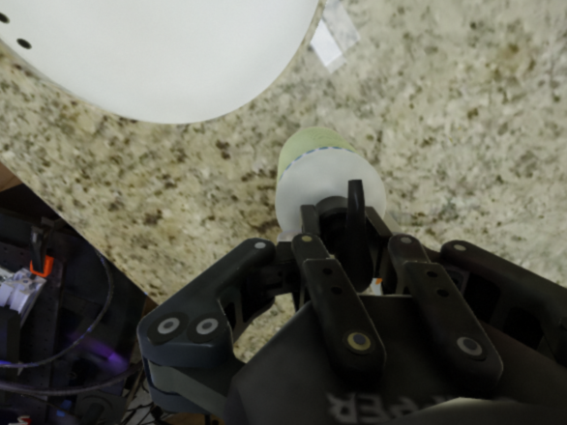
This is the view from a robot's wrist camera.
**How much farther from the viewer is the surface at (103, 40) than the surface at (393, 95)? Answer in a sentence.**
The surface at (103, 40) is 73 millimeters farther back.

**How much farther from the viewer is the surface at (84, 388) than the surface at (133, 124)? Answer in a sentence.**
The surface at (84, 388) is 241 millimeters farther back.

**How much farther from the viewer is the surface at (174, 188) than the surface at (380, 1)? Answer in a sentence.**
The surface at (174, 188) is 67 millimeters farther back.

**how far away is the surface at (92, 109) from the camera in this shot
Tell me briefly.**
Depth: 306 millimeters.

